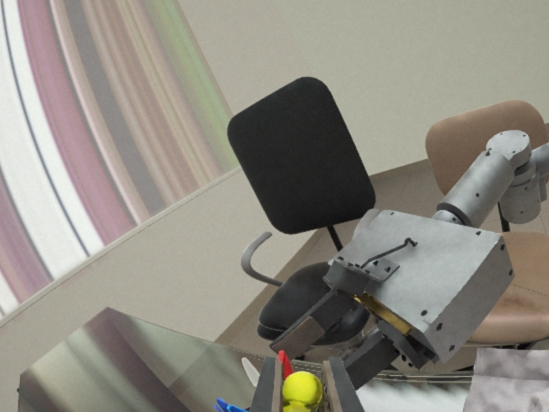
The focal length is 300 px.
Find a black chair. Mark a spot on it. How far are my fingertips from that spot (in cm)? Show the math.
Where the fingertips would meet: pixel (301, 387), depth: about 9.4 cm
Black chair: pixel (295, 171), depth: about 106.1 cm
Ahead = object depth - fingertip depth = 106.1 - 9.4 = 96.7 cm
Right of the fingertips: about 1.8 cm
Down from the fingertips: about -16.1 cm
Distance = sqrt(ahead^2 + right^2 + down^2) = sqrt(96.7^2 + 1.8^2 + (-16.1)^2) = 98.0 cm
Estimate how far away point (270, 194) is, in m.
1.163
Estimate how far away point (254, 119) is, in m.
1.062
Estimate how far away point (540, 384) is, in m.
0.162
